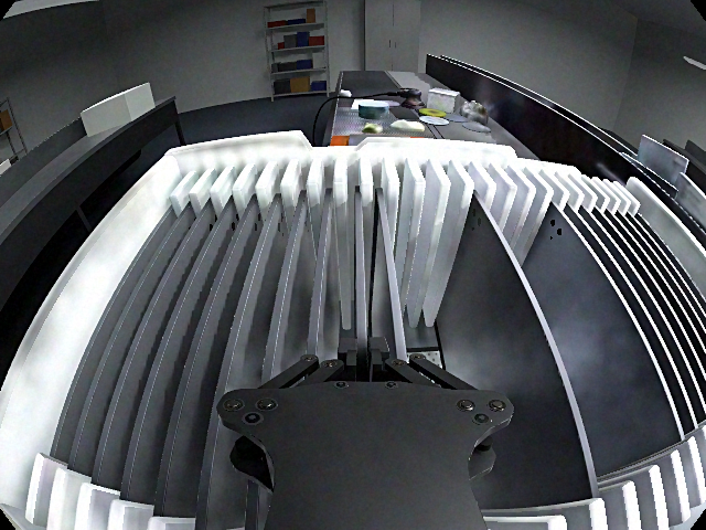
does the camera sit more than 14 inches from the thin grey panel seen at <317, 325>
Answer: No.
Along the camera's optical axis, how much farther is the spot at <453, 367> than the spot at <583, 330>? Reply in plain English.
Answer: Approximately 4.2 inches.
The spot at <337, 364> closer than 10 inches to the lens?
Answer: Yes.
Does the spot at <491, 124> lie farther from the camera than the spot at <591, 278>?
Answer: Yes.
How far off is the thin grey panel seen at <317, 325> from the spot at <583, 330>? Reply in plain English.
Answer: Roughly 9.1 inches in a straight line.
How far is the spot at <671, 231> from the spot at <591, 278>? Reply in plain English.
Answer: roughly 6.6 inches
